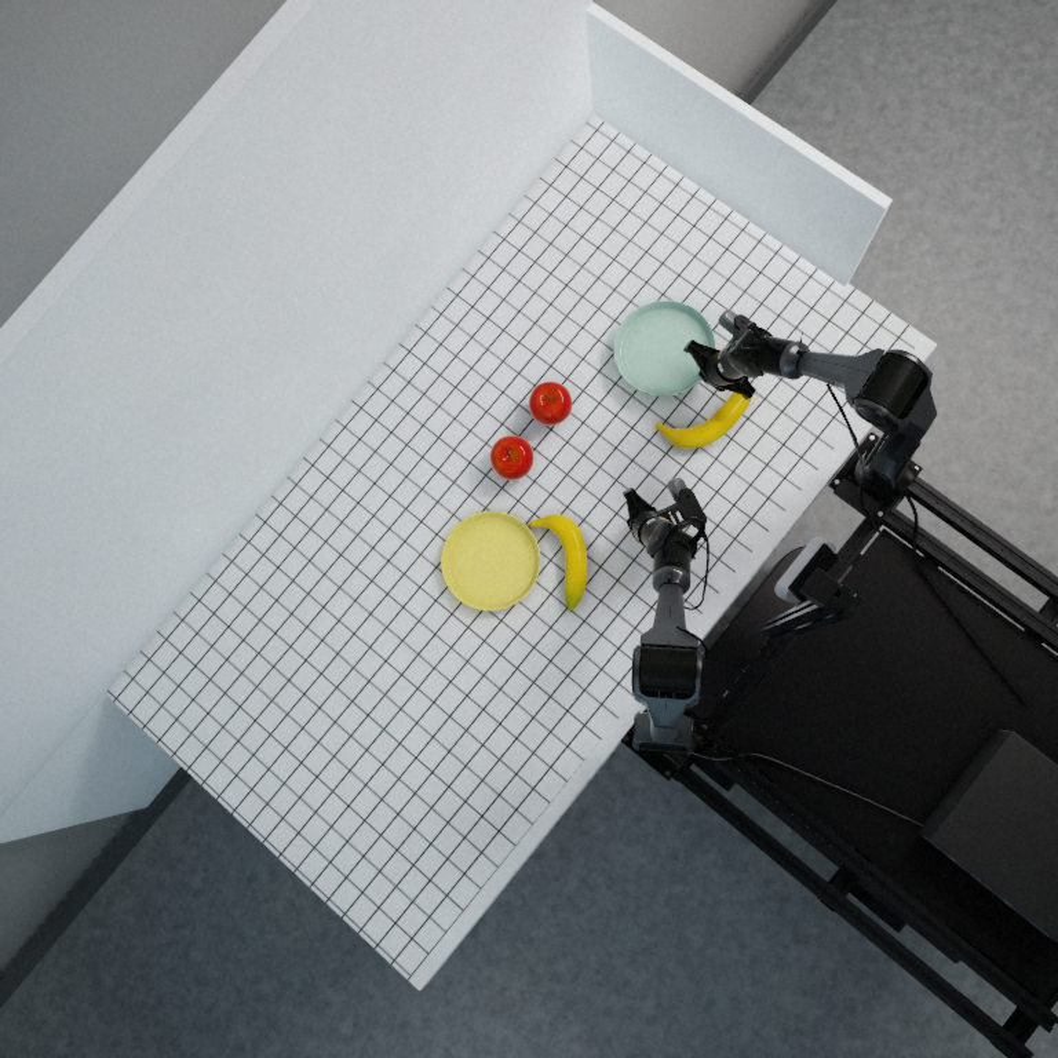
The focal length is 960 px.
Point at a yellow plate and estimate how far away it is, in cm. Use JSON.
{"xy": [488, 554], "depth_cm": 179.5}
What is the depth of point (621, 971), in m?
2.361
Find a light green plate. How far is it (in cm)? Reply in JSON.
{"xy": [667, 375], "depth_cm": 178.8}
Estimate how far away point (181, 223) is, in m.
1.168
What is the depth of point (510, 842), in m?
1.711
